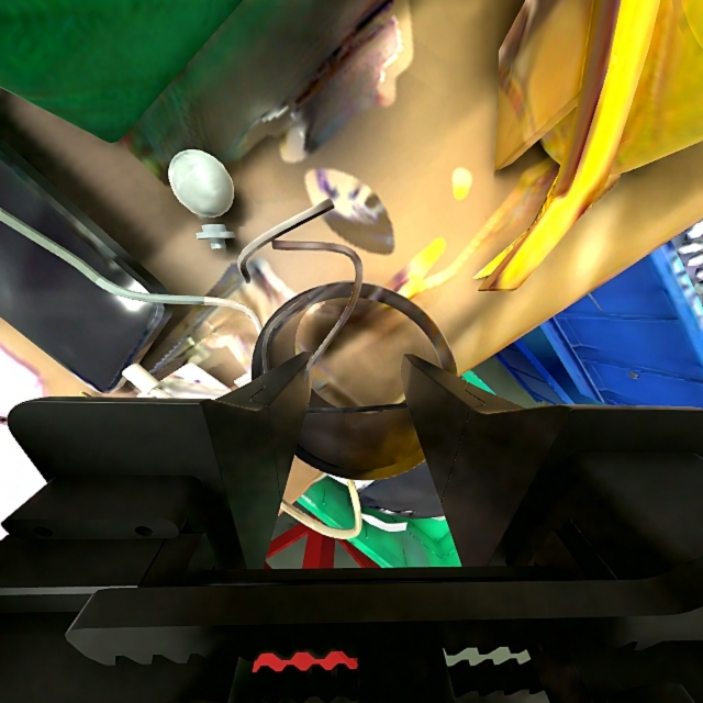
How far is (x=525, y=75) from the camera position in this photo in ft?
0.337

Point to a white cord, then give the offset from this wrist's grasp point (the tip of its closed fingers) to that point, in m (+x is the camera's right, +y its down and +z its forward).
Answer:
(13, 222), offset (-0.124, -0.051, -0.025)

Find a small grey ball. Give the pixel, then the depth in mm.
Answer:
(202, 194), 111 mm

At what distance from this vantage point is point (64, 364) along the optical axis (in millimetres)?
139

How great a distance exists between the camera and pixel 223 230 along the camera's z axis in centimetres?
12.5

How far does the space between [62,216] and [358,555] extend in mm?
1011

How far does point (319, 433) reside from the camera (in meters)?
0.111

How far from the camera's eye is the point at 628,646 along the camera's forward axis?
1.29 inches

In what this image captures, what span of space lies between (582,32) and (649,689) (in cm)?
14.9

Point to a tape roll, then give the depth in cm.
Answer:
(275, 336), 9.2 cm

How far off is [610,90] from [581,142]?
0.039 feet

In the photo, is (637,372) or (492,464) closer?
(492,464)

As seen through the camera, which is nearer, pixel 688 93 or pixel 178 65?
pixel 688 93

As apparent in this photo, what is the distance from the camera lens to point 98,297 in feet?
0.377

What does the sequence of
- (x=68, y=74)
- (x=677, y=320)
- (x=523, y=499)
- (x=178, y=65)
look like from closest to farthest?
(x=523, y=499) < (x=68, y=74) < (x=178, y=65) < (x=677, y=320)

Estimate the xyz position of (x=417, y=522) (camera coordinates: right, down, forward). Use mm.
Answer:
(166, 426, 618)

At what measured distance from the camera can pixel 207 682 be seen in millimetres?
29

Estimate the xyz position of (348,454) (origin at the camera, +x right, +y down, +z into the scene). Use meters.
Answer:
(-0.001, 0.044, 0.107)

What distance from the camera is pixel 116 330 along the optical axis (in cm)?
12.1

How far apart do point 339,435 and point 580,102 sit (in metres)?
0.146
